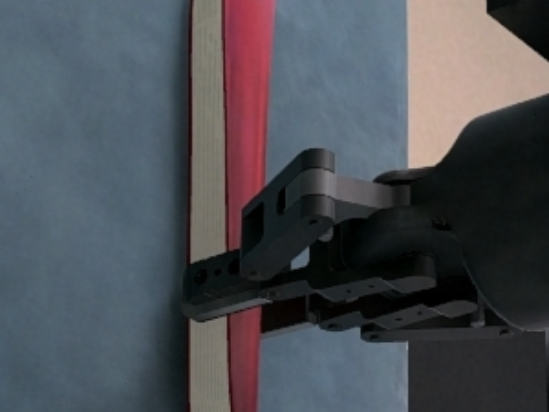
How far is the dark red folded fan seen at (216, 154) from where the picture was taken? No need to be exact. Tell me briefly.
Close to 70 cm.
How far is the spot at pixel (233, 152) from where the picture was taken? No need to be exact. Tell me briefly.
Close to 70 cm.
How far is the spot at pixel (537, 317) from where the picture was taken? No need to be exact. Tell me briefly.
Close to 60 cm.
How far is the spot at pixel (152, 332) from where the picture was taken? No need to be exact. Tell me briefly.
Close to 67 cm.
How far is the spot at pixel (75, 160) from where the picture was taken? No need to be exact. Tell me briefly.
Close to 66 cm.
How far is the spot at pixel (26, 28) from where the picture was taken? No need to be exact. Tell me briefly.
Close to 66 cm.
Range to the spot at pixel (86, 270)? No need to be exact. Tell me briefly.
Estimated at 65 cm.
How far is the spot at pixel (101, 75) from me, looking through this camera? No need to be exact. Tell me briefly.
Approximately 68 cm.
